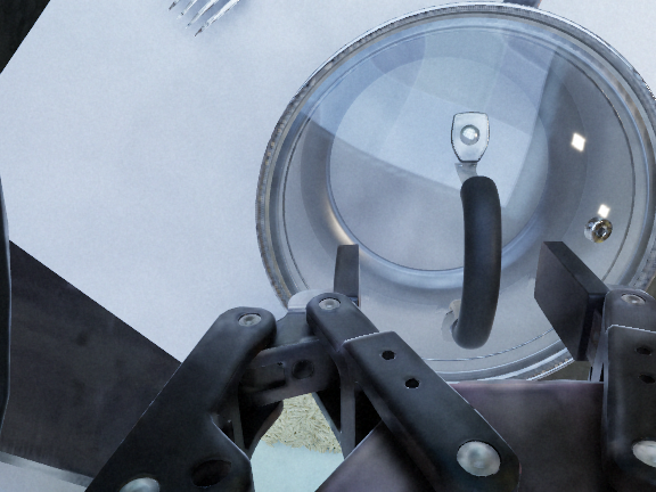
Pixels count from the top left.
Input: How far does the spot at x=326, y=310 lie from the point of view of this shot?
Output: The spot at x=326, y=310 sits about 0.119 m away.
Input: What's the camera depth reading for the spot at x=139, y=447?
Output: It's about 0.082 m away.
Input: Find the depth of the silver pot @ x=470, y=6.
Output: Around 0.175 m.
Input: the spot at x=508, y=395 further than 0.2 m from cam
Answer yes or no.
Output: No
